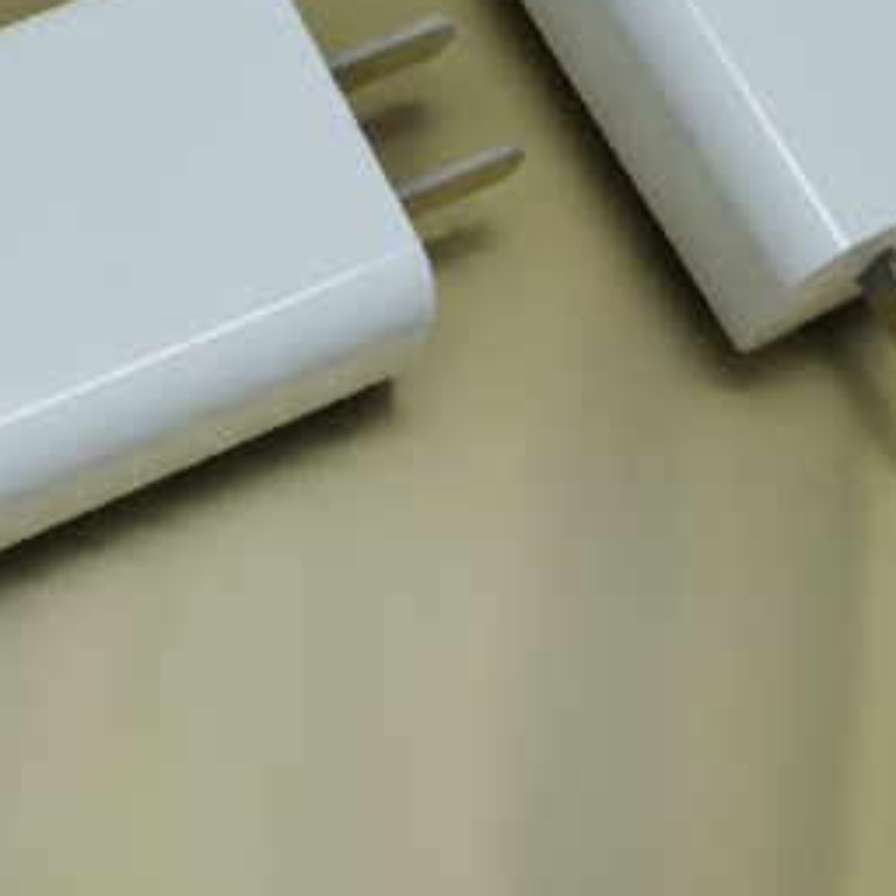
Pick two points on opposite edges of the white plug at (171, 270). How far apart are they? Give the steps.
Real size ≈ 3.8 cm
Opposite edges: (55, 7), (247, 440)
Size in pixels = √((247 - 55)² + (440 - 7)²) = 474 px
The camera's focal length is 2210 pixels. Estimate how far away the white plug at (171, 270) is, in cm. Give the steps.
Depth = focal length · real size / size in pixels = 2210 · 3.8 / 474 = 17.7 cm
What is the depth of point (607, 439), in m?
0.197
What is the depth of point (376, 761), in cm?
18.8
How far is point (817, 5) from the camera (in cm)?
18.4
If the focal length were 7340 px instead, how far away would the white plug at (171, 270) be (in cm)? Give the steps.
Depth = focal length · real size / size in pixels = 7340 · 3.8 / 474 = 58.8 cm
